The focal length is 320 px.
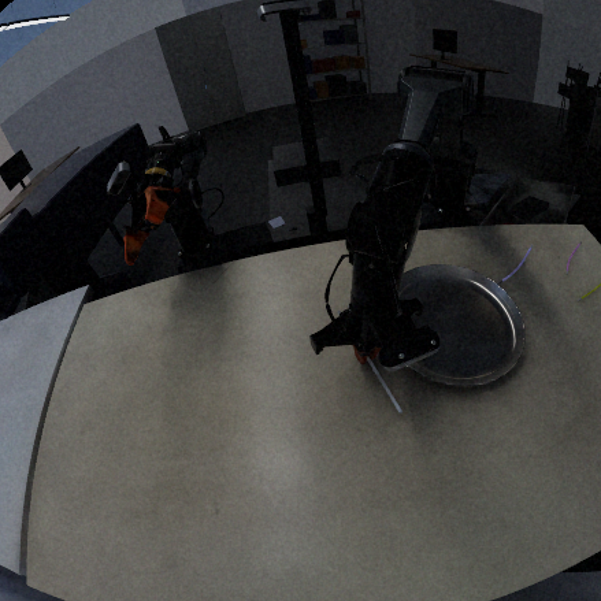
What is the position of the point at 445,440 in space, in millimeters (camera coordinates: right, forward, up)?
(199, 381, -187)

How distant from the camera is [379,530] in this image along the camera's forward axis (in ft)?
1.04

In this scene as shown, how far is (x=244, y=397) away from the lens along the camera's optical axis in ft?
1.59

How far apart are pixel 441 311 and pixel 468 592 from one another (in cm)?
44.4

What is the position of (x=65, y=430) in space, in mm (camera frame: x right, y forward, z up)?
(-489, 501, -239)

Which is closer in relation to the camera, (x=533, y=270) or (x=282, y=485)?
(x=282, y=485)

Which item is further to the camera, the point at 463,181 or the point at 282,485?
the point at 463,181

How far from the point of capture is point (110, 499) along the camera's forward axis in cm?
39.6

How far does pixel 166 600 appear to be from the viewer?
0.922 ft

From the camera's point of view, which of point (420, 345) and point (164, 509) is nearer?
point (420, 345)

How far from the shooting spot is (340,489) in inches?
14.38

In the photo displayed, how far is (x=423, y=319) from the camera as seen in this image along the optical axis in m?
0.52

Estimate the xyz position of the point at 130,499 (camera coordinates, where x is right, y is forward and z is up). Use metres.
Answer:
(-0.279, 0.394, -0.299)

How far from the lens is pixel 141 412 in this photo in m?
0.50

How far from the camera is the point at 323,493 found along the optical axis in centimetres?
36.5

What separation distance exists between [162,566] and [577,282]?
3.048 ft

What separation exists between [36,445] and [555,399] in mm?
991

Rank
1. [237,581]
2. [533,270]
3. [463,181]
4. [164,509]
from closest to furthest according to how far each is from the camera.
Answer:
[237,581] → [164,509] → [533,270] → [463,181]

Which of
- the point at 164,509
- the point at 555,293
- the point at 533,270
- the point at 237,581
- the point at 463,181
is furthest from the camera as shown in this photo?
the point at 463,181

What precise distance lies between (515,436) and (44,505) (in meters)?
0.84

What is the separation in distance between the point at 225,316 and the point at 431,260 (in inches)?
16.69

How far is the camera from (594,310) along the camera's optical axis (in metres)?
0.47

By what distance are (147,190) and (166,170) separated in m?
0.11
